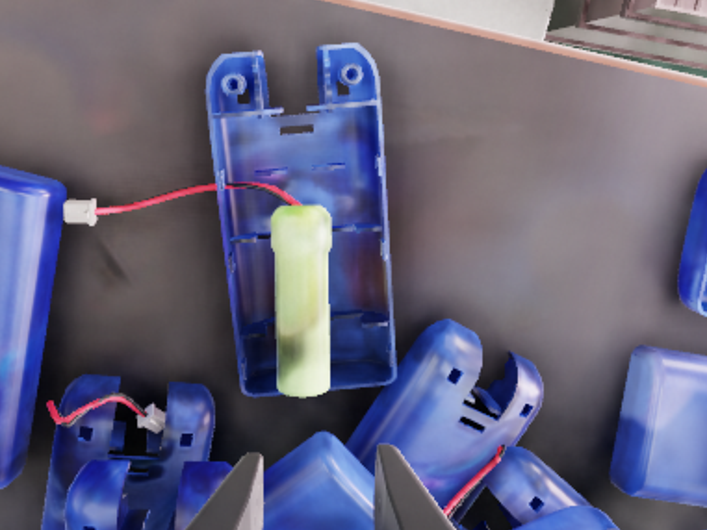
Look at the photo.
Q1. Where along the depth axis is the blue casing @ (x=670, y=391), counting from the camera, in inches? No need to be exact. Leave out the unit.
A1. 7

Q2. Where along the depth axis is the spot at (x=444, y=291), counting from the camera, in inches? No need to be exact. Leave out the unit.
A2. 7

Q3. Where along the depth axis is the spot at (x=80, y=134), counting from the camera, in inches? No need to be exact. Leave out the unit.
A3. 6

